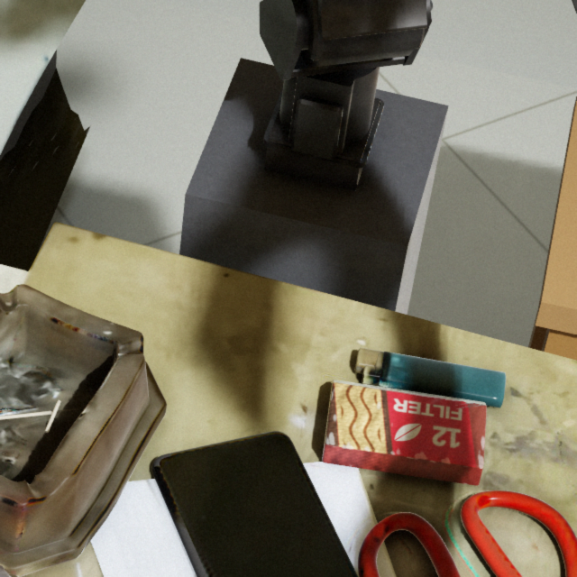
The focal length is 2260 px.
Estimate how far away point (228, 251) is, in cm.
141.0
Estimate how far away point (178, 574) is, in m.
1.171
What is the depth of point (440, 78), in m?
2.454
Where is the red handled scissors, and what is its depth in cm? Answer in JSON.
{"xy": [526, 503], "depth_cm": 122.0}
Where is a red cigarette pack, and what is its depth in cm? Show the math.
Location: (436, 429)
Edges: (327, 420), (484, 444)
Size in pixels = √((484 - 327)² + (444 - 420)²) = 159 px
True size ≈ 8.7 cm
Depth = focal length · true size / size in pixels = 2260 · 8.7 / 159 = 123.7 cm
